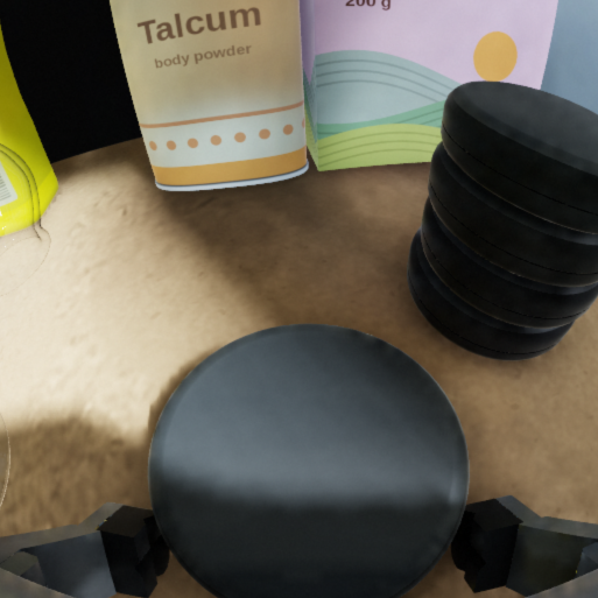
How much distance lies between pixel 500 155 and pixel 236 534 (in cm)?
10.8

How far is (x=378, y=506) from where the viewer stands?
6.8 centimetres

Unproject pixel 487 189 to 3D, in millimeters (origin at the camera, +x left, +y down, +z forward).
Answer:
(-53, -31, 91)

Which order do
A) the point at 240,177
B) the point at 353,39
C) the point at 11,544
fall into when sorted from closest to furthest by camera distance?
the point at 11,544 < the point at 353,39 < the point at 240,177

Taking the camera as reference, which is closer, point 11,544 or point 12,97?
point 11,544

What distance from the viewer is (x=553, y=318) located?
3.97 inches

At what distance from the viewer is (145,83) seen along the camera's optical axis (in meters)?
0.164

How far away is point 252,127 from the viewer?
0.612ft

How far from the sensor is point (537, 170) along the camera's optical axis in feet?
0.240

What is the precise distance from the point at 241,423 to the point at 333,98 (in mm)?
177

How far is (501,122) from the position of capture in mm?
79

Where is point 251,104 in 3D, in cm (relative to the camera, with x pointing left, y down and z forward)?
(2.6, -10.3, 17.6)

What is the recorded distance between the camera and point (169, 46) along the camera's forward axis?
0.147 metres

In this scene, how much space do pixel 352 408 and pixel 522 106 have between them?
10.4cm

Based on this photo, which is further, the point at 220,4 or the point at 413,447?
the point at 220,4

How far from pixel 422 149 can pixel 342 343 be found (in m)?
0.177

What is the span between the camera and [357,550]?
62mm
